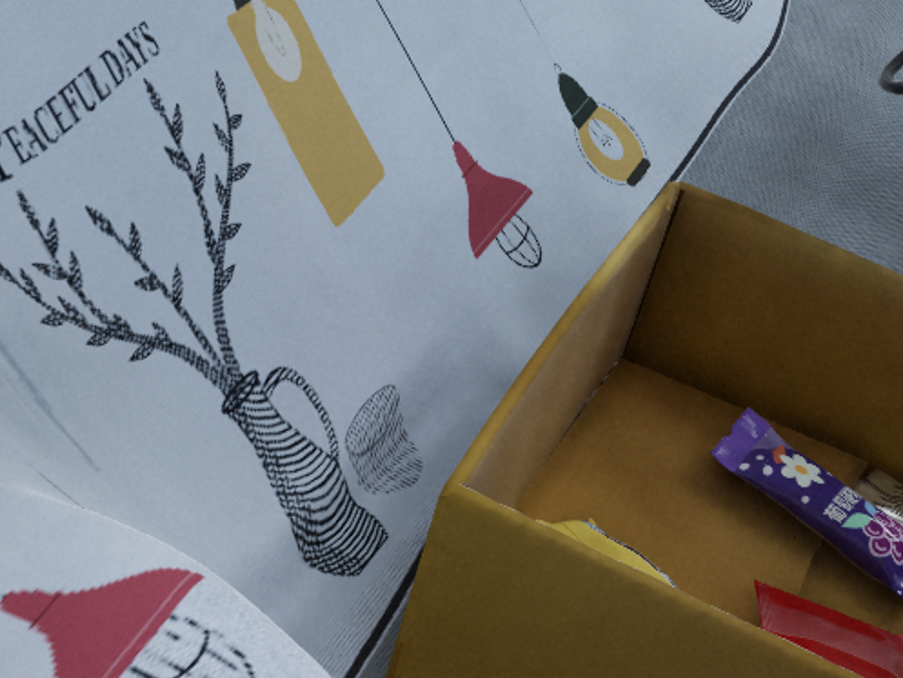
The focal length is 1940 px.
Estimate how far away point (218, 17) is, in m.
0.83
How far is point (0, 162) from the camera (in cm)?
70.7
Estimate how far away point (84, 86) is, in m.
0.75
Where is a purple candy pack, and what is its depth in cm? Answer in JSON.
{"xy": [749, 451], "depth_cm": 86.0}
